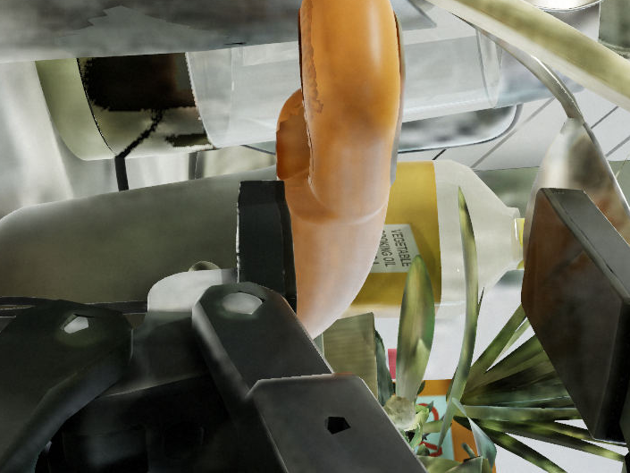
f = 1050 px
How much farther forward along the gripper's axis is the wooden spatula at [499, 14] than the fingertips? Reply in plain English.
Looking down the gripper's axis, the fingertips are behind the wooden spatula at [499, 14] by 24 millimetres.

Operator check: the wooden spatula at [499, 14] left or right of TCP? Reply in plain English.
To center on the wooden spatula at [499, 14], the arm must translate right.

